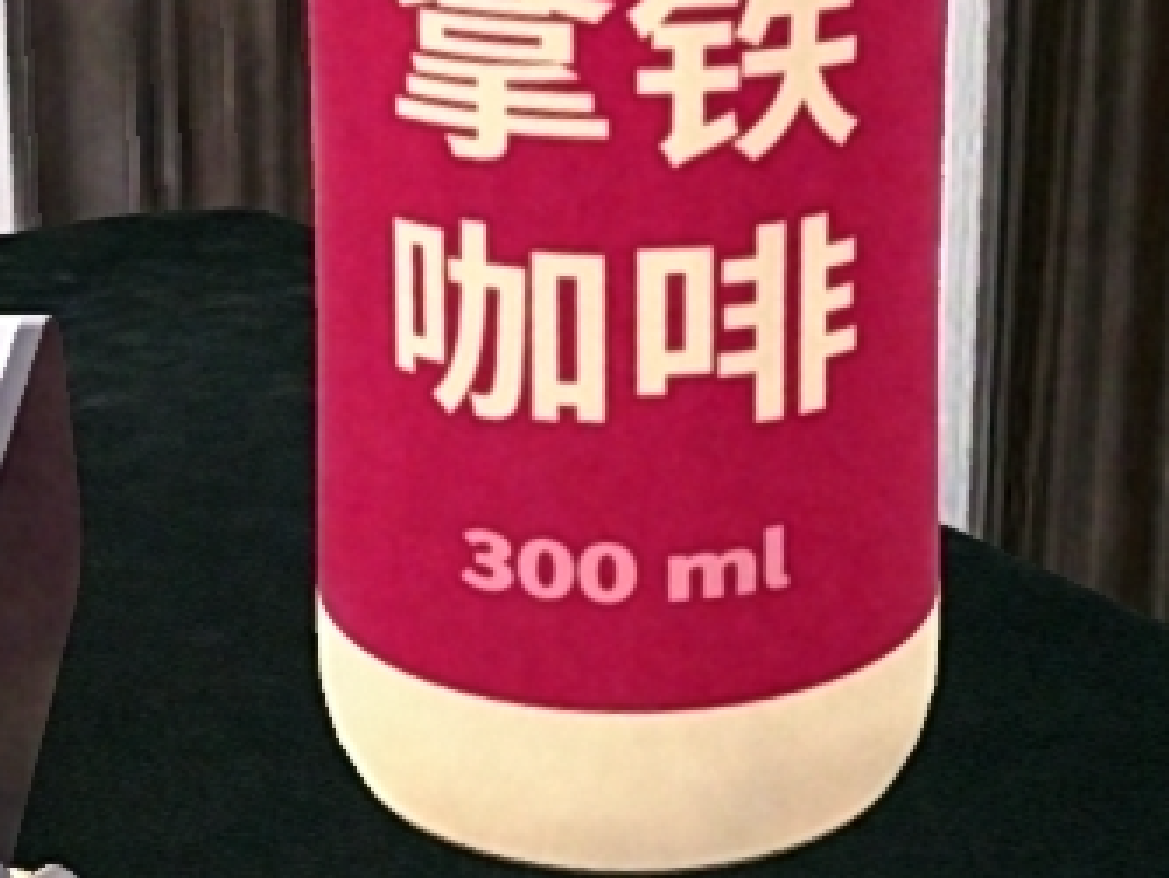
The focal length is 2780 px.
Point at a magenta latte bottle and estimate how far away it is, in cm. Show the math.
Location: (628, 550)
Opposite edges: (312, 120), (941, 120)
Span in pixels = 941 − 312 = 629 px
True span ≈ 5.2 cm
Distance from the camera = focal length × true span / span in pixels = 2780 × 5.2 / 629 = 23.0 cm
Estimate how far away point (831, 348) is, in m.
0.226
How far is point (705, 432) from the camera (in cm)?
22.3
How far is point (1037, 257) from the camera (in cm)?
131.3
